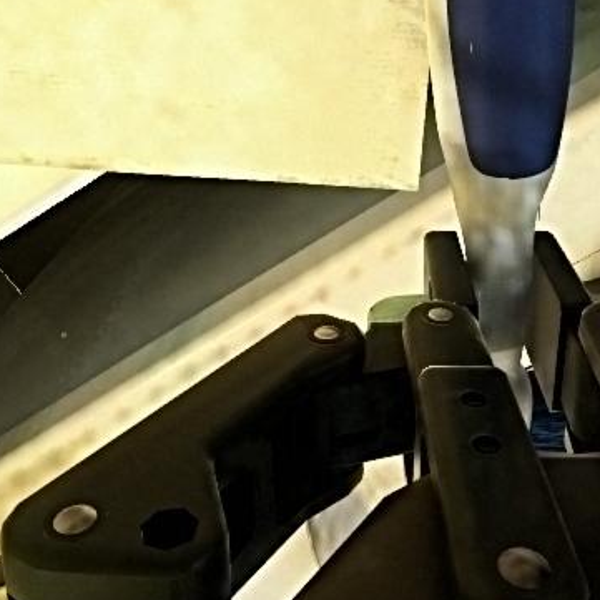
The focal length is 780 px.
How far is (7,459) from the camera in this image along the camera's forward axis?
426 mm

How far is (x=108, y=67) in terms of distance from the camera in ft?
0.779

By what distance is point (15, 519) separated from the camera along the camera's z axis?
87 millimetres

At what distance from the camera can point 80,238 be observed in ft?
3.247

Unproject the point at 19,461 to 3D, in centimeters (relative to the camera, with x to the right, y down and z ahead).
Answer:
(-14.2, 8.1, 42.4)

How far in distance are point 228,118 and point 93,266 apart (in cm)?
54.7

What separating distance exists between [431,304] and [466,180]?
2.7cm

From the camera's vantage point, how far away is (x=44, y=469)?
16.74 inches

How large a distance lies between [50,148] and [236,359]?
0.539 ft

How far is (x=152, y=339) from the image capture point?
447mm

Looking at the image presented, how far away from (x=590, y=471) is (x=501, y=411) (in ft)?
0.046

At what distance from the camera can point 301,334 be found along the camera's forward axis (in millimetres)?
121

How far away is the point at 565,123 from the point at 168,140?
0.577 ft

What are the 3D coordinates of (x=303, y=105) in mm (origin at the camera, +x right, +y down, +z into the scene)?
(1, -61, 240)

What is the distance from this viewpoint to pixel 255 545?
112mm

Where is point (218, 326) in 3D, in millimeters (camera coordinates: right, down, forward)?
(-39, 12, 384)

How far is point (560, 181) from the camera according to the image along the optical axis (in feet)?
1.099
